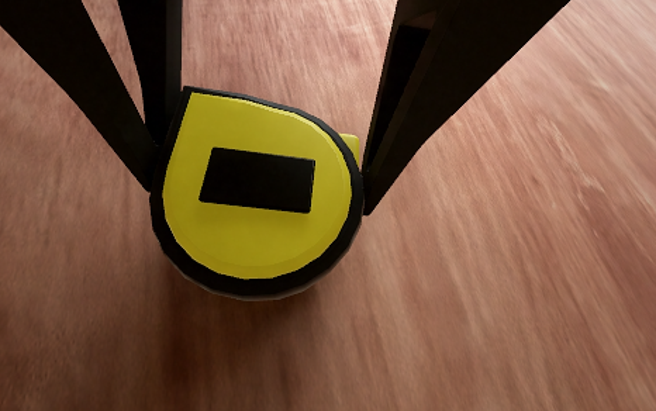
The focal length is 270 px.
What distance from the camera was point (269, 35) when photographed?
157 mm

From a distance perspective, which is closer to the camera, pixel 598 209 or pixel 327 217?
pixel 327 217

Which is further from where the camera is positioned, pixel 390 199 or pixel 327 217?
pixel 390 199

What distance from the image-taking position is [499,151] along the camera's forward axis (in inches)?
5.71

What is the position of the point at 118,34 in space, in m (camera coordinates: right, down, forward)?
(-0.117, -0.096, 0.144)

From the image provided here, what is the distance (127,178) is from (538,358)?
0.188 metres

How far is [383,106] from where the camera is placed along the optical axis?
91 mm

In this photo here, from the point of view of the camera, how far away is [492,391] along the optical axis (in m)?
0.103

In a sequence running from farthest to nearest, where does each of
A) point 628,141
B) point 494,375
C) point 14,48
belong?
point 628,141 → point 14,48 → point 494,375

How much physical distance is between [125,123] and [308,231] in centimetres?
5.6

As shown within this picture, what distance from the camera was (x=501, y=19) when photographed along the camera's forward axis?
1.83 inches

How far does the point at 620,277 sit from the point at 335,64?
177 mm

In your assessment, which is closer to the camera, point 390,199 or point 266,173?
point 266,173

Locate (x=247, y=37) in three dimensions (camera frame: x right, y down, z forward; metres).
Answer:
(-0.048, -0.100, 0.154)

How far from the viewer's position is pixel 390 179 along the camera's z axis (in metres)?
0.078

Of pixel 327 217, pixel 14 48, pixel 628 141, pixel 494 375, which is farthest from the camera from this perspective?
pixel 628 141

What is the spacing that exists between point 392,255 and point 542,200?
3.40 inches

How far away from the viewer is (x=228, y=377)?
0.094 meters

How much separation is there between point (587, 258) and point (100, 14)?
0.287 metres

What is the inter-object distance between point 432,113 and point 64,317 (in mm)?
139

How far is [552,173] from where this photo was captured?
0.471ft

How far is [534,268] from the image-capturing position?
0.123 m

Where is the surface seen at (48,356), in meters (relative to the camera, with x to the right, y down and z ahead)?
(-0.096, 0.052, 0.090)
